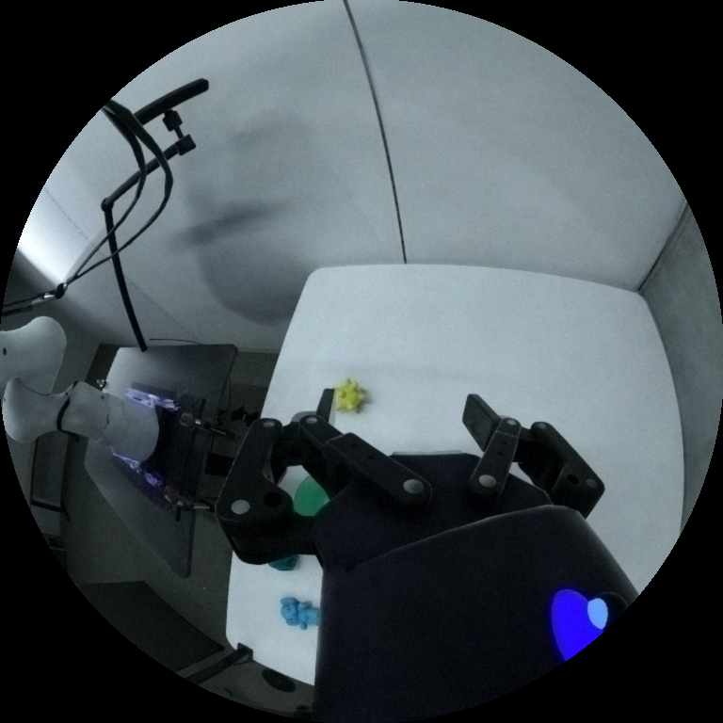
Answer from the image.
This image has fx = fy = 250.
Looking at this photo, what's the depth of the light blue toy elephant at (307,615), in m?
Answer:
0.314 metres from the camera.
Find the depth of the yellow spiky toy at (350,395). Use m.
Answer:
Roughly 0.495 metres.
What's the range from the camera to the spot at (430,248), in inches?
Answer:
25.0 inches.
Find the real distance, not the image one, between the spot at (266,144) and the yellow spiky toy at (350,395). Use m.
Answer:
That's roughly 0.617 metres.
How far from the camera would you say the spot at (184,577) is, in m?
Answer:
0.308 metres, roughly.
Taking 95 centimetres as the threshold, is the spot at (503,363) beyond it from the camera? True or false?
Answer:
False
